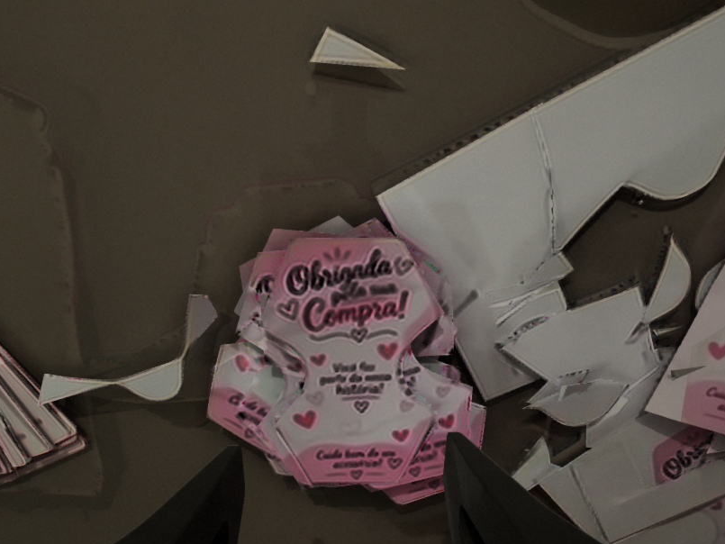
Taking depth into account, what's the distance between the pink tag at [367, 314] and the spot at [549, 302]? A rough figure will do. around 6 centimetres
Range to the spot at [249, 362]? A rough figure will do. around 15 centimetres
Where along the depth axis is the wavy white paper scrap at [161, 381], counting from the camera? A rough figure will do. around 14 centimetres
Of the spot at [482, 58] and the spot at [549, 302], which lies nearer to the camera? the spot at [482, 58]
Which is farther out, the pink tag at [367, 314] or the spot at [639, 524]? the spot at [639, 524]
